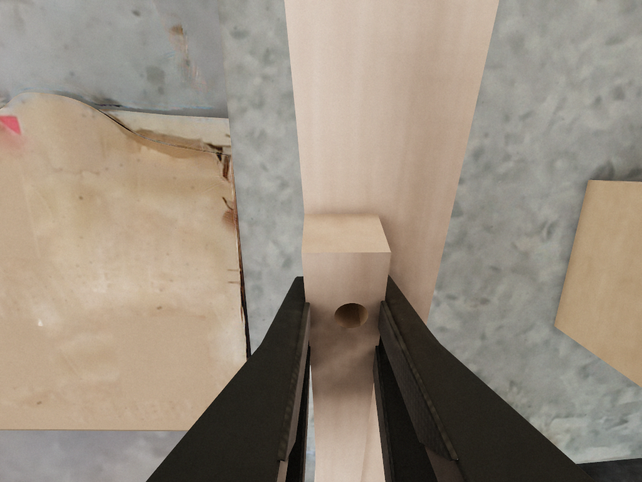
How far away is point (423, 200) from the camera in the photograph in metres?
0.09

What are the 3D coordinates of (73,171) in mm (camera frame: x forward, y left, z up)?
(916, 696, 195)

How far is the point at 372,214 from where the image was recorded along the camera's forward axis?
0.09 meters

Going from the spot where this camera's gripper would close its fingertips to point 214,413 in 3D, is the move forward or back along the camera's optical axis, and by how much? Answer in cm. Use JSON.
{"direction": "back", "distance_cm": 5.3}

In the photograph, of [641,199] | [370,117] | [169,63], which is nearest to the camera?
[370,117]

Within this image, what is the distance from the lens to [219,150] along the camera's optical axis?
2.999 feet

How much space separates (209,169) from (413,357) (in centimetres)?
94.7

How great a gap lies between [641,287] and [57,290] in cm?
130.1

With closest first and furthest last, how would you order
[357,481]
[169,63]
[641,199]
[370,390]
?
[370,390], [357,481], [641,199], [169,63]

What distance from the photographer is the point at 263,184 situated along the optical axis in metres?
0.28

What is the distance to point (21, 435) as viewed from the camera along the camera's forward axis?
49.14 inches

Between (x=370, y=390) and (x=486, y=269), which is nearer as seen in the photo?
(x=370, y=390)

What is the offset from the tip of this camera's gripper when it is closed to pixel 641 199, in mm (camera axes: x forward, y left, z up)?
(132, -226, 45)

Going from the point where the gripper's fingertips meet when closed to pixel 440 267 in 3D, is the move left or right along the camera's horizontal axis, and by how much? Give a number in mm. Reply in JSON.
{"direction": "right", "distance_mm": 104}

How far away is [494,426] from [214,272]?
1.01 metres

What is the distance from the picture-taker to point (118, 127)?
34.81 inches

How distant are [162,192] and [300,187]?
795 millimetres

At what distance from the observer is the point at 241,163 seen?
0.27 m

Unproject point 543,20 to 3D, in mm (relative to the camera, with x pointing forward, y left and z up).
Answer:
(252, -172, 170)

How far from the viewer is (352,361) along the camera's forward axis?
97 mm

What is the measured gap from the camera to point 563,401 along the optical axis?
340mm

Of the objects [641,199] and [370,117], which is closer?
[370,117]

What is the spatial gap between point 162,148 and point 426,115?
3.158 feet

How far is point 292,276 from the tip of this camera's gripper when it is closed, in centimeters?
19.9

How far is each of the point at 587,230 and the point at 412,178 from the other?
0.927ft

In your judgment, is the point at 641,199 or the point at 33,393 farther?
the point at 33,393

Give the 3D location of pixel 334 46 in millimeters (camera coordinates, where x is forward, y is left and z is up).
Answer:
(73, -3, 43)
